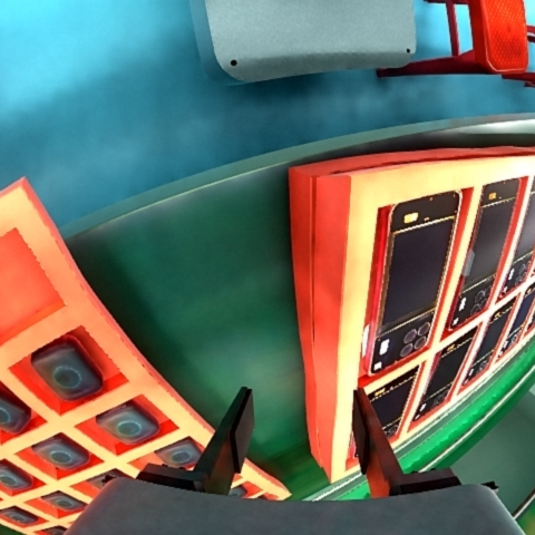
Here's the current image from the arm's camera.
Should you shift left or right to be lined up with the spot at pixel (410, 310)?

Right.

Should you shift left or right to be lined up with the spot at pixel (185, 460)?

Left.

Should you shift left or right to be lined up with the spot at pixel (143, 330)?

Left.

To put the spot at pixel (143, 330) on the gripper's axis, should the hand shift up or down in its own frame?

Up.

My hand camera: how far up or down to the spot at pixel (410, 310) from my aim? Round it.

2 inches up.

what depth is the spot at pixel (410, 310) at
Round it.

10 inches.

